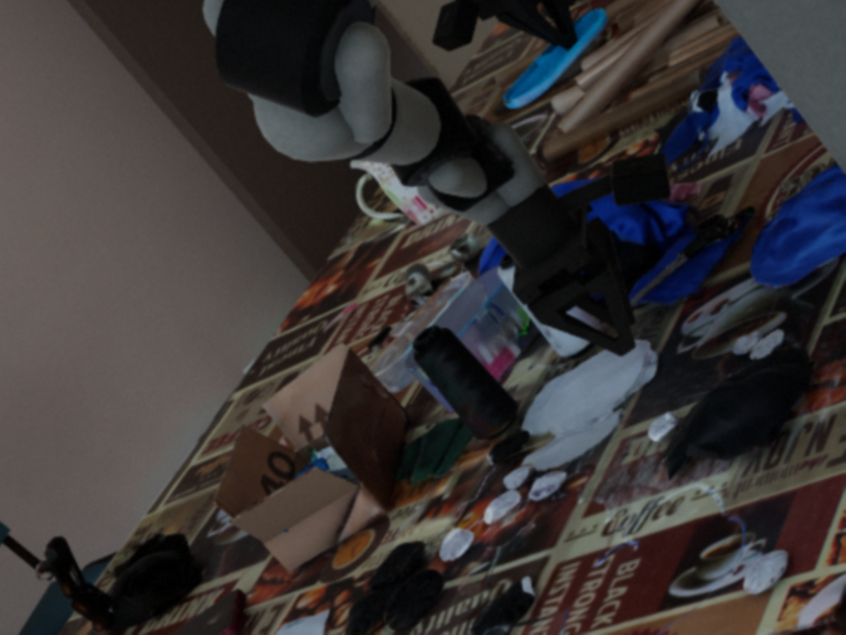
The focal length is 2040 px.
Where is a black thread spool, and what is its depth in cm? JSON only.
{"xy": [492, 419], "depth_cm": 177.3}
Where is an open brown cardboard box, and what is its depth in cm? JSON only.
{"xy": [352, 419], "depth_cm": 185.2}
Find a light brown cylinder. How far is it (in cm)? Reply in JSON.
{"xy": [633, 64], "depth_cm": 228.8}
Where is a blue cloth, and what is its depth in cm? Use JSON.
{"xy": [813, 236], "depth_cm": 164.9}
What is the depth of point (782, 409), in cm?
144.3
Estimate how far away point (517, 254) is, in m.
1.54
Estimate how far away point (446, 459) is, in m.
1.82
